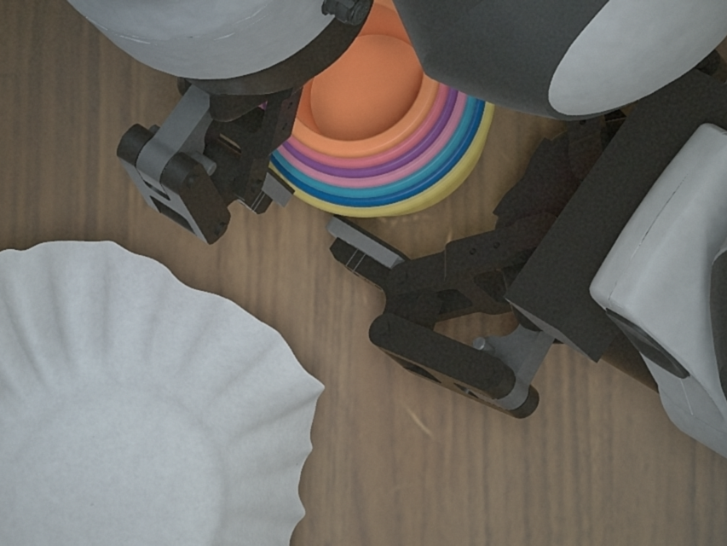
Need depth of the light blue cup at column 343, row 192 from the camera. Measure in cm.
Answer:
Around 113.8 centimetres
How far does the camera sit from the dark blue cup at column 455, row 154? Measure in cm.
Answer:
Around 113.8 centimetres
does the reddish-pink cup at column 393, row 154 sit further than 74 centimetres away from the lens
Yes or no?
Answer:
Yes
distance camera the purple cup at column 441, row 124
Measure in cm.
Answer:
Around 112.6 centimetres
Please determine how far apart the dark blue cup at column 455, row 154 and the light blue cup at column 343, row 192 are. Measure in cm.
Answer:
Around 4.0 centimetres
How far from the camera would you say the spot at column 272, row 248 is? Measure in cm.
Answer:
Around 119.7 centimetres
How far away does the spot at column 440, row 26 sit from the point where this was shot? Measure in cm.
Answer:
Around 81.0 centimetres
Where along the depth axis is the spot at column 149, row 159, counting from the camera? Measure in cm.
Answer:
Around 101.6 centimetres
